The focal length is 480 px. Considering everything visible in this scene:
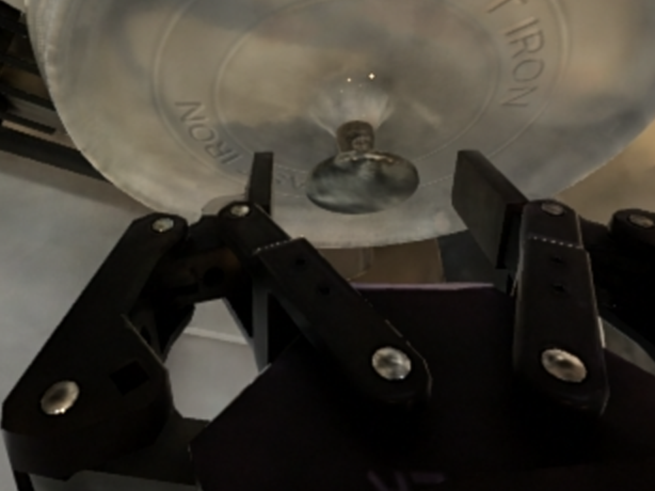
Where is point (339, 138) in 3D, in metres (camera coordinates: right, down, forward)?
(0.003, -0.041, 0.170)

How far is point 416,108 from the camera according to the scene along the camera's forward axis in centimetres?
18.6

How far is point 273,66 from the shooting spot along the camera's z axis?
15.8 cm

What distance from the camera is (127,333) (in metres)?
0.085

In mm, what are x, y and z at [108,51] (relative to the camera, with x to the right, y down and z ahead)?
(-74, -66, 143)

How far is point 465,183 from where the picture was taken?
161 mm

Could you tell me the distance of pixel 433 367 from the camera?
0.288ft

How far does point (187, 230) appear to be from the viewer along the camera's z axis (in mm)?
113

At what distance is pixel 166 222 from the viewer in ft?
0.369

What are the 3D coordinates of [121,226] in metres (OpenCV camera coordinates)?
(-0.223, -0.027, 0.497)

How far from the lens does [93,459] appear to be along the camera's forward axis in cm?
7.5

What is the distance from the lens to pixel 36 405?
73 millimetres
